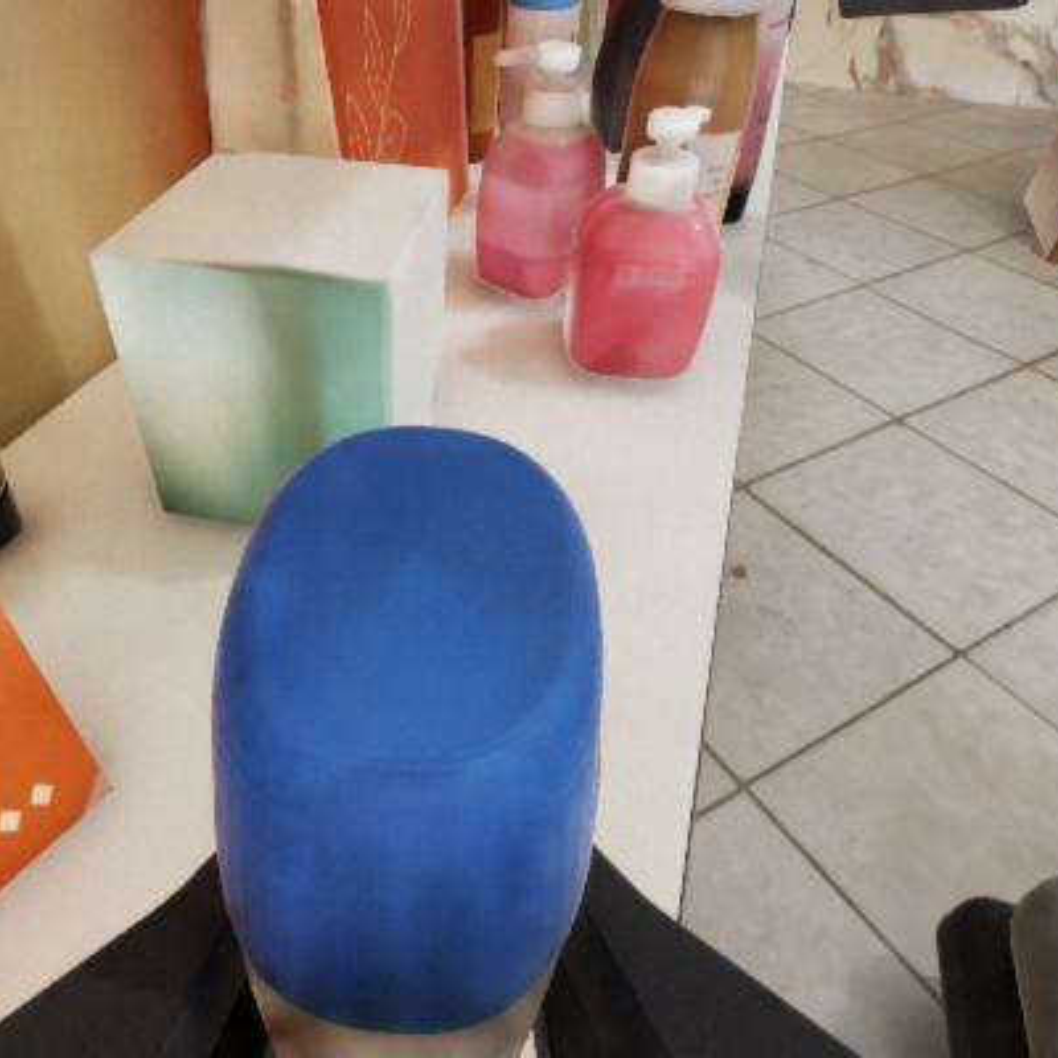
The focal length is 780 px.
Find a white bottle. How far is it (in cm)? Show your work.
Pixel: (406, 654)
Edges: (212, 741), (599, 741)
Span in the image = 599 − 212 = 387 px
True span ≈ 2.9 cm
Distance from the camera = focal length × true span ÷ span in the image = 780 × 2.9 ÷ 387 = 5.8 cm
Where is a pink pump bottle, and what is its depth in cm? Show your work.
Pixel: (622, 281)
Edges: (627, 378), (663, 158)
Span in the image = √((663 − 627)² + (378 − 158)²) = 223 px
True span ≈ 9.2 cm
Distance from the camera = focal length × true span ÷ span in the image = 780 × 9.2 ÷ 223 = 32.2 cm
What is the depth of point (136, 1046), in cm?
5.5
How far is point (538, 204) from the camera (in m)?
0.385
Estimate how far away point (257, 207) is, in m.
0.255
